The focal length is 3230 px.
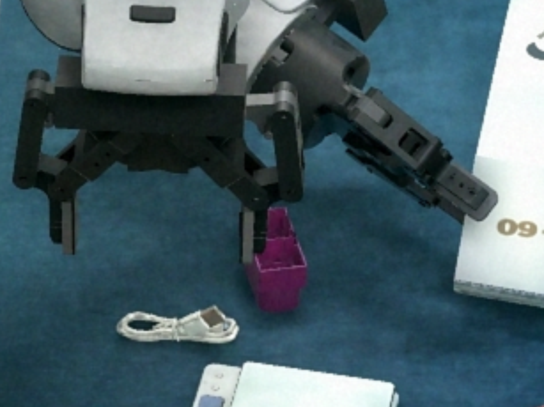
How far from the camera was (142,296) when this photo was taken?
210.6cm

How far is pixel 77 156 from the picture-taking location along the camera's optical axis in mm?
1638

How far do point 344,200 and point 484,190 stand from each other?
0.172 metres

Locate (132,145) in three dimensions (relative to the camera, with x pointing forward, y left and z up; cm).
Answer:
(161.7, 7.0, 2.9)

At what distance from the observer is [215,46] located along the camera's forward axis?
1509mm

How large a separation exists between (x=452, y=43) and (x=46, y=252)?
37.3 cm

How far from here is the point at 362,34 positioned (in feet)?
7.005

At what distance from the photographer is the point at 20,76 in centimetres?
228.9

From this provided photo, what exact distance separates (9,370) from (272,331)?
0.172 metres

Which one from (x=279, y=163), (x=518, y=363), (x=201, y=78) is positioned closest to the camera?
(x=201, y=78)

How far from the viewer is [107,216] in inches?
85.40

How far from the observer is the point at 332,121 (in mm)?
2089

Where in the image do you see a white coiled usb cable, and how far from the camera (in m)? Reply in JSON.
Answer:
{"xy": [215, 324], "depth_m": 2.059}

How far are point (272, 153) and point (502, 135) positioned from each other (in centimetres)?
19.0

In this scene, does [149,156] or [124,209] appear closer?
[149,156]

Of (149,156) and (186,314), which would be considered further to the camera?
(186,314)

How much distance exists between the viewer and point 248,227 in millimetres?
1658

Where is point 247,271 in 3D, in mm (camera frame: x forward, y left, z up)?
(2124, 16, -45)
